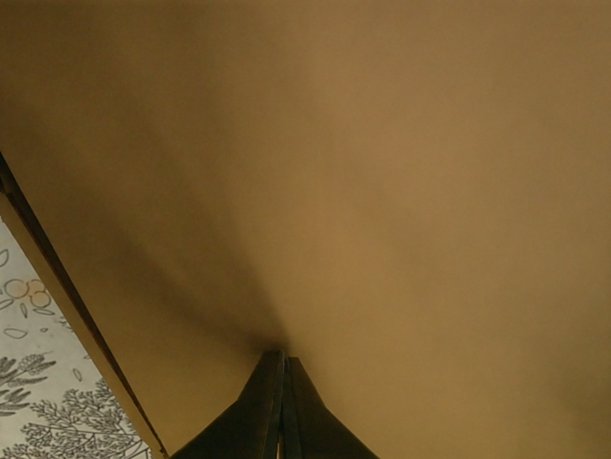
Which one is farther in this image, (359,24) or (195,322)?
(195,322)

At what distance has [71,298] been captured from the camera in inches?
5.75

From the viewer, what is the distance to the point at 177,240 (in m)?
0.135

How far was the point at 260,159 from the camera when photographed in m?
0.127

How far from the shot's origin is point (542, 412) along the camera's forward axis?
16.2 cm

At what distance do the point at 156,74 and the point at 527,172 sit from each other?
0.091m

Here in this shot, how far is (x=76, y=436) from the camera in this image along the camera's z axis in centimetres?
25.5

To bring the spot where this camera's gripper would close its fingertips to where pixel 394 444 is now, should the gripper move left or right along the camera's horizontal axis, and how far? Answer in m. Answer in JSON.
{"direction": "right", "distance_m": 0.033}

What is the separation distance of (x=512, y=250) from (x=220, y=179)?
3.04 inches

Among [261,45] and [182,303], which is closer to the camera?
[261,45]

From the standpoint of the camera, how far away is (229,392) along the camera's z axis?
155 mm

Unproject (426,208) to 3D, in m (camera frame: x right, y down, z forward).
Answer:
(0.030, -0.005, 0.134)

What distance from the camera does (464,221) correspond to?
135 mm

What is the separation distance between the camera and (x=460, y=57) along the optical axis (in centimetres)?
11.9

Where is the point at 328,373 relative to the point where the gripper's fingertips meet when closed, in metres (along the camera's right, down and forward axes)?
(0.012, 0.011, 0.014)

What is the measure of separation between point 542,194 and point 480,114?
2.7cm

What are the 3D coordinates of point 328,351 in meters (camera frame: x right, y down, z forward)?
(0.006, 0.034, 0.151)

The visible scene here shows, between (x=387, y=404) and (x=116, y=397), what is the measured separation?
0.269ft

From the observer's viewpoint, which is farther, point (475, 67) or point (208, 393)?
point (208, 393)

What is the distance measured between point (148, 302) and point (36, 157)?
4.5 cm

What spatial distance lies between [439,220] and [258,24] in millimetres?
64

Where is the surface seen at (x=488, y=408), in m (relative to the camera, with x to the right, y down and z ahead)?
(0.055, 0.054, 0.161)

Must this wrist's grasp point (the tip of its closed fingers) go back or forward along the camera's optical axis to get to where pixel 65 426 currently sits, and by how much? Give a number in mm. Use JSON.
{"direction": "forward", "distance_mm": 112}

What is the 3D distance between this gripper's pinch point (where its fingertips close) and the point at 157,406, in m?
0.047

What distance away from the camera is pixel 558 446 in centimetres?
16.8
